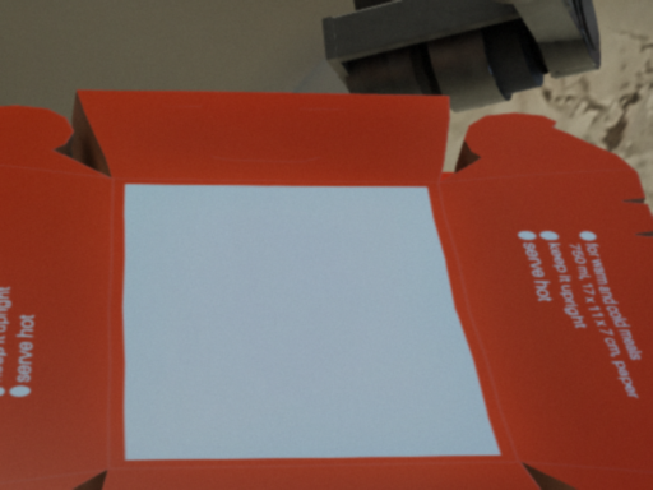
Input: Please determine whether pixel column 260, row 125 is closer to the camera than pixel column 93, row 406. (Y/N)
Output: N
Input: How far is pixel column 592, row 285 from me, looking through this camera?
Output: Pixel column 592, row 285 lies at roughly 27.1 inches from the camera.
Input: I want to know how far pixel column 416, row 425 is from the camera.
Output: Relative to the camera, pixel column 416, row 425 sits at a depth of 24.0 inches.
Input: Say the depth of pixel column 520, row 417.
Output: The distance from the camera to pixel column 520, row 417 is 24.2 inches.
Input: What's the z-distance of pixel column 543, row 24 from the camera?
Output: Measured from the camera, pixel column 543, row 24 is 46.7 inches away.
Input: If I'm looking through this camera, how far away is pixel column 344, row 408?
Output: Pixel column 344, row 408 is at a depth of 24.2 inches.
